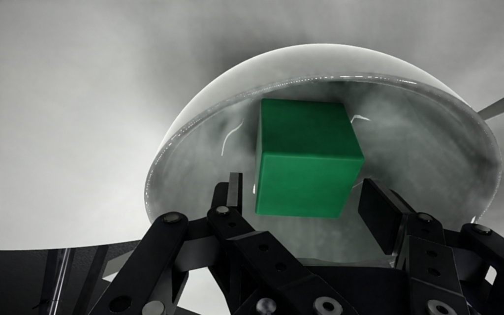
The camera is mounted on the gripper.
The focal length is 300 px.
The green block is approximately 5.6 cm in width.
